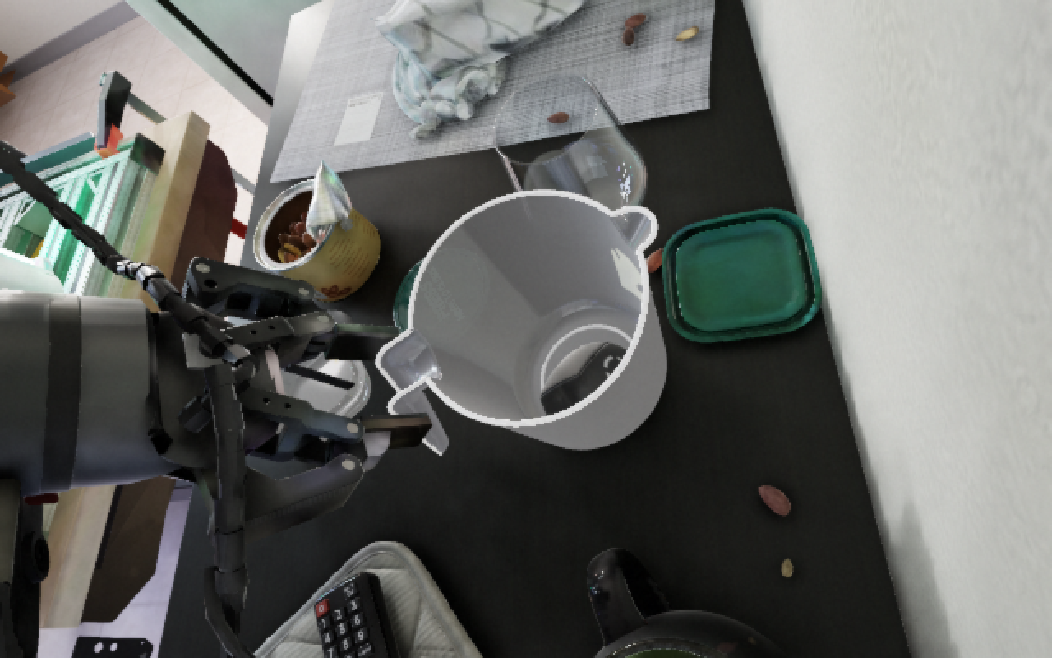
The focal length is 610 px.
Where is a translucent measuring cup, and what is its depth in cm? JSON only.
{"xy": [536, 255], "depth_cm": 37.7}
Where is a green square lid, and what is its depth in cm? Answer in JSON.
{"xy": [720, 291], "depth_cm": 39.0}
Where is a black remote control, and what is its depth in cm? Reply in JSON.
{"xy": [350, 635], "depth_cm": 36.2}
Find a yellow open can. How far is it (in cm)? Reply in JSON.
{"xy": [359, 255], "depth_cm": 50.8}
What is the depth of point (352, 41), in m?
0.68
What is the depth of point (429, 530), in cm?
41.1
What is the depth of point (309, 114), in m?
0.66
